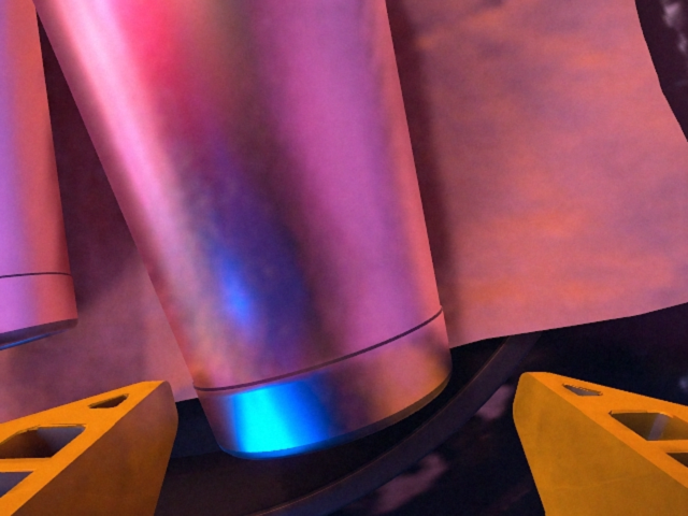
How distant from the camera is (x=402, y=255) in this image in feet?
0.263

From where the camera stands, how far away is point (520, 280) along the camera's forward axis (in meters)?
0.124

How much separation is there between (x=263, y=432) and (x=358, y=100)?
6.3 centimetres

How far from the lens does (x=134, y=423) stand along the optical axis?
0.258ft

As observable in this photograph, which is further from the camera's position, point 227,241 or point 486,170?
point 486,170

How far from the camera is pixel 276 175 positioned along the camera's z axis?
7.0 centimetres

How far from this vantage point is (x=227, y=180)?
2.74 inches

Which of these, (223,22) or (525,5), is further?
(525,5)

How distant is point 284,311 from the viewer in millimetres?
71

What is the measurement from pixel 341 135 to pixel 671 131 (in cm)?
9.4

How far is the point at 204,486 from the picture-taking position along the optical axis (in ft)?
0.435

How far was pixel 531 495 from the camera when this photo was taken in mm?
133

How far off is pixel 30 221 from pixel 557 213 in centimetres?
14.7

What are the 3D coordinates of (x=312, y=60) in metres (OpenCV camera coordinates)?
(-0.005, -0.034, 0.072)

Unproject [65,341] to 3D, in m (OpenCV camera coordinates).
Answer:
(-0.096, 0.029, 0.143)

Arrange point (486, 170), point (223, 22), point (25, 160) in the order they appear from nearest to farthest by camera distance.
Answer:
point (223, 22), point (25, 160), point (486, 170)
